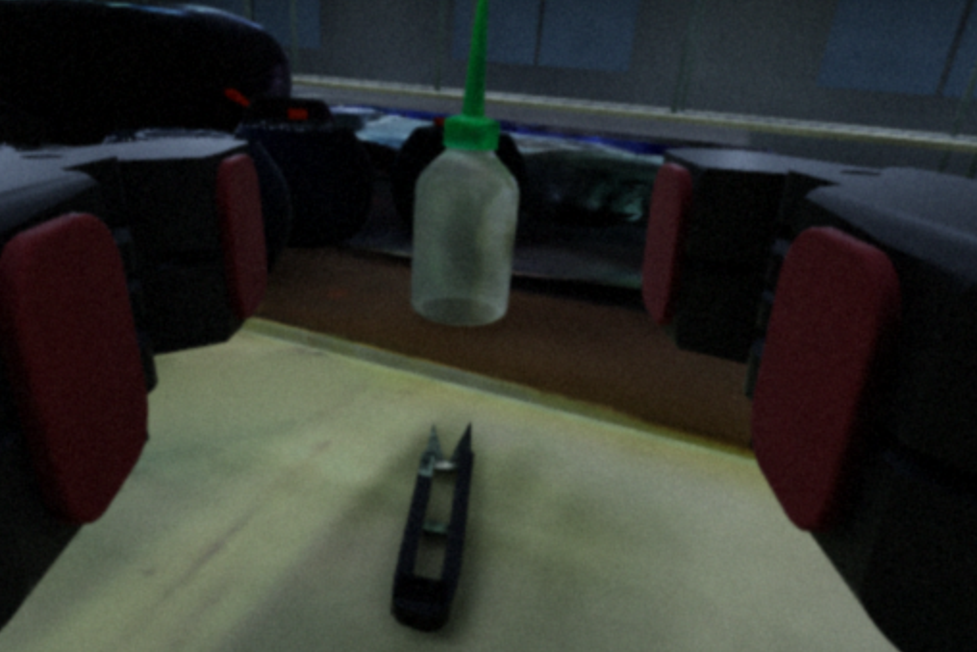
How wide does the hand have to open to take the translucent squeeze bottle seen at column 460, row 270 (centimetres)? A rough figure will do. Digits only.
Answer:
6
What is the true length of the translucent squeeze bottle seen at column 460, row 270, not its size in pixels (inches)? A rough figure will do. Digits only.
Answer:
4
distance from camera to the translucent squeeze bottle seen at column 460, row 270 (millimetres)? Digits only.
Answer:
385
